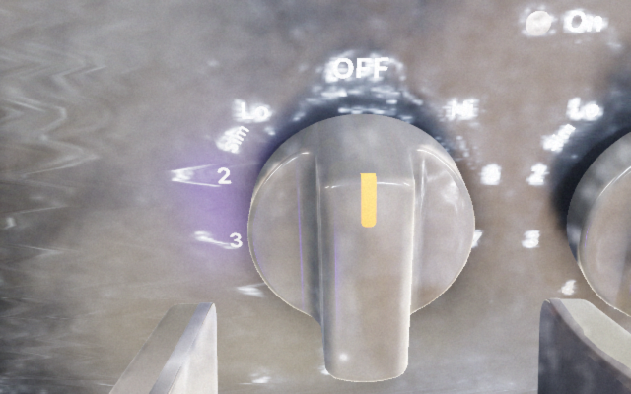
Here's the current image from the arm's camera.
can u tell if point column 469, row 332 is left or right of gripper Right for point column 469, row 332.
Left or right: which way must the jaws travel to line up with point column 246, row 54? Confirmed: left.
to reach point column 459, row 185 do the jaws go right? yes
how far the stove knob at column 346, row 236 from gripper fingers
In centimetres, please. approx 3.7 centimetres
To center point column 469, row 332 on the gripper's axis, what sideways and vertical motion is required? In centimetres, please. Shift 3.3 centimetres right and 2.5 centimetres down.
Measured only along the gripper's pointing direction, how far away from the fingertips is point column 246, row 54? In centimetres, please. Around 6.0 centimetres forward.
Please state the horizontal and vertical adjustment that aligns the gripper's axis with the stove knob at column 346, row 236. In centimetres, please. Go 0.3 centimetres left and 1.2 centimetres up.
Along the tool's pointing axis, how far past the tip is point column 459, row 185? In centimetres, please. That'd be 5.4 centimetres.
